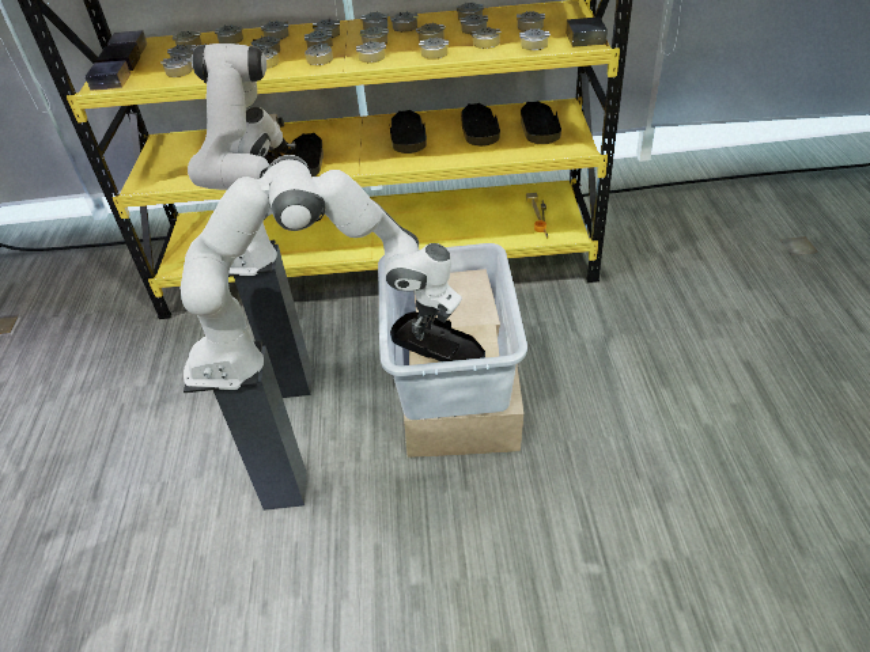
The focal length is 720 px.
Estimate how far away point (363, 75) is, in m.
2.47
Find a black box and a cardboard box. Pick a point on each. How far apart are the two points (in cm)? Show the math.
Black box: at (112, 69), depth ≈ 248.2 cm
Cardboard box: at (424, 442), depth ≈ 249.2 cm
Difference in the image plane ≈ 168.4 cm
Depth difference = 249.2 - 248.2 = 1.0 cm
Distance = √(difference in the image plane² + depth difference²) = √(168.4² + 1.0²) = 168.4 cm
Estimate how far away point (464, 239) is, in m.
3.09
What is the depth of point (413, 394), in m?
2.29
